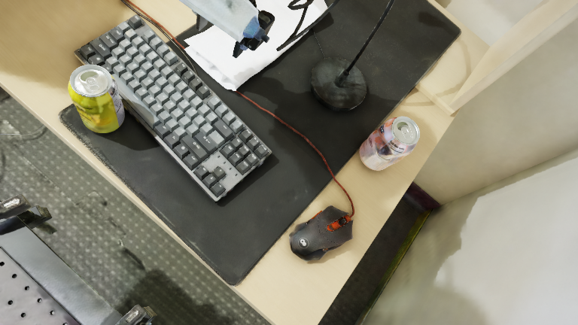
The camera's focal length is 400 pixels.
I'm trying to tell which is farther from the camera, the pink soda can near <384, 153> or the point at <528, 91>.
the point at <528, 91>

How much distance separates the camera from the point at <1, 306>?
557 millimeters

The black desk lamp near <348, 86> — depth?
810 millimeters

In this image, is the black computer mouse near <326, 238> over 1000 millimeters away from the camera? Reply YES or NO.
NO

Depth to the yellow soda can near <96, 85>, please.
567 millimeters

Is the camera closer to the point at <96, 317> than to the point at <138, 266>? Reply YES or NO.
YES

How far back from the lens is the point at <53, 148>?
1388 millimeters

